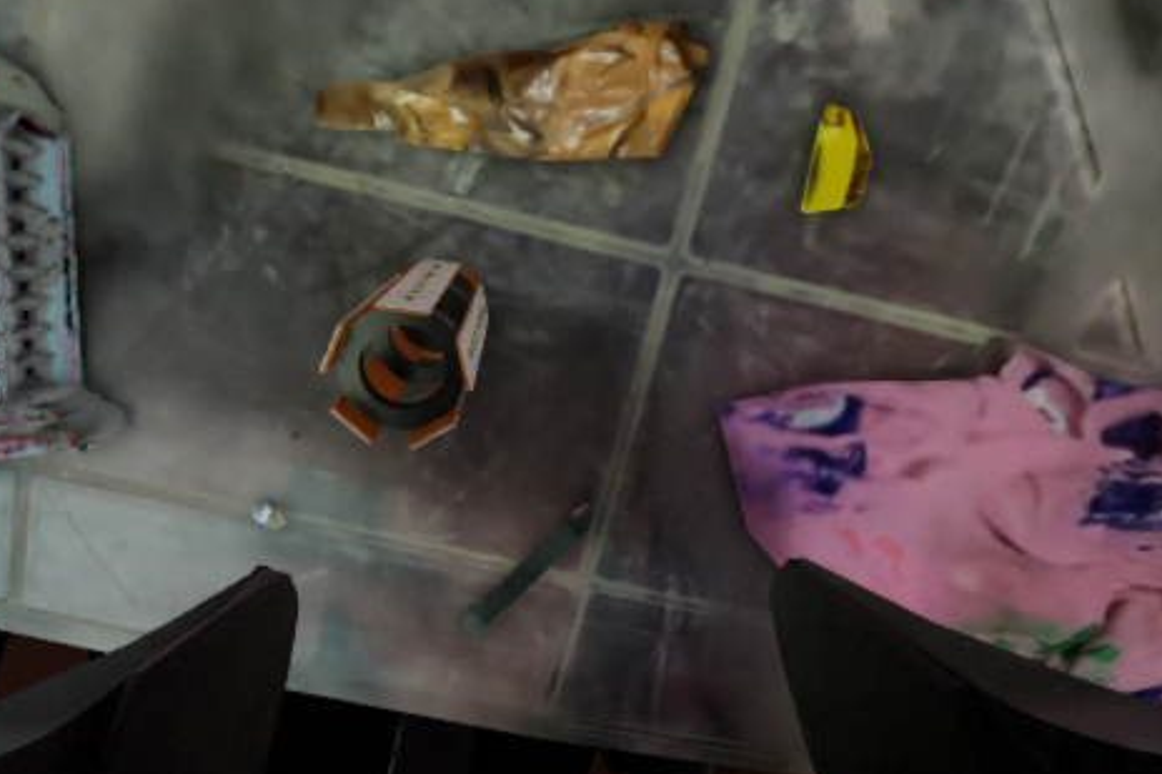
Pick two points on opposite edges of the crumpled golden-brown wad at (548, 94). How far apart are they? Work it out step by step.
Actual size ≈ 13.5 cm
Opposite edges: (315, 110), (693, 85)
Size in pixels = sqrt((693 - 315)^2 + (110 - 85)^2) = 379 px
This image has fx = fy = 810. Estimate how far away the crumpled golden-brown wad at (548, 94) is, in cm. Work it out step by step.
Distance from the camera = focal length * actual size / size in pixels = 810 * 13.5 / 379 = 28.9 cm
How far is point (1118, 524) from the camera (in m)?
0.303
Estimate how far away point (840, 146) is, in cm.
29.2
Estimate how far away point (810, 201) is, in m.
0.298
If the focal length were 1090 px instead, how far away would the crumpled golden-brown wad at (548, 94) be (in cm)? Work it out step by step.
Distance from the camera = focal length * actual size / size in pixels = 1090 * 13.5 / 379 = 38.8 cm
